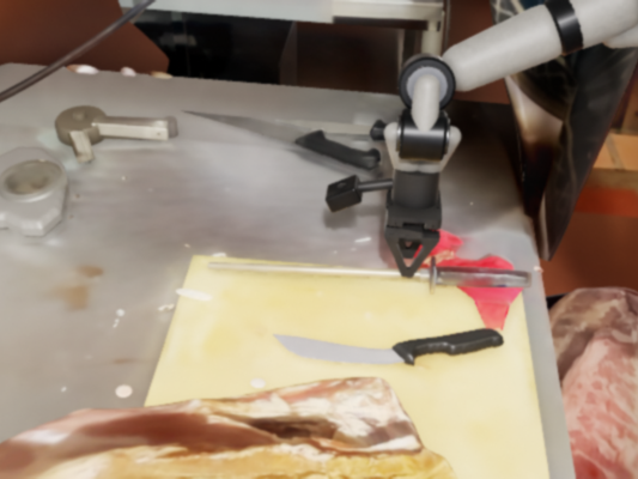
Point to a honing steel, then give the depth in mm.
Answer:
(455, 272), 965 mm

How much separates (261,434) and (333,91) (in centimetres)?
86.0

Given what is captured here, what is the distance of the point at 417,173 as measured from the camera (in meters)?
0.890

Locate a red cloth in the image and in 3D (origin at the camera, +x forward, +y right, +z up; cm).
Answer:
[496, 303], at (96.1, 22.7, -8.2)

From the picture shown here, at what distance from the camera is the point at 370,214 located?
1.147 metres

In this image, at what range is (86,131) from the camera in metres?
1.250

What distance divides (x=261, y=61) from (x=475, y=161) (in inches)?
45.76

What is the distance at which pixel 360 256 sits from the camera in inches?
42.27

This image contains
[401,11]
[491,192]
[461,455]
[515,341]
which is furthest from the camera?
[401,11]

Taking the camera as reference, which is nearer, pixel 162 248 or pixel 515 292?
pixel 515 292

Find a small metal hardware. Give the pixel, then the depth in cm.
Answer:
(73, 120), 126.6 cm

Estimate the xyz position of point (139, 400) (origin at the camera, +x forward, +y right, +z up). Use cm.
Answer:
(87.4, -21.0, -18.8)

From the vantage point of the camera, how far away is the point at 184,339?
916 millimetres

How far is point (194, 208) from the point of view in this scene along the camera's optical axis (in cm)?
114.9

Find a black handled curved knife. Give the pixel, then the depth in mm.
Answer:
(481, 341), 898 mm

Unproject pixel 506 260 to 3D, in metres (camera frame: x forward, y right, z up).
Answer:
(1.025, 0.257, -0.029)

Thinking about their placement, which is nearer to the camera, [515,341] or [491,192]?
[515,341]

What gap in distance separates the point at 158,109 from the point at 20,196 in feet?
1.155

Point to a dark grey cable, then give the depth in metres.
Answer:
(111, 29), 1.330 metres

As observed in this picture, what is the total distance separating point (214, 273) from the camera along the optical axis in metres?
1.006

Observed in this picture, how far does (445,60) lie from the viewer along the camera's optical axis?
2.748 feet

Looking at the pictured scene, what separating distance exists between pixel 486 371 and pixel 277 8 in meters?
0.809
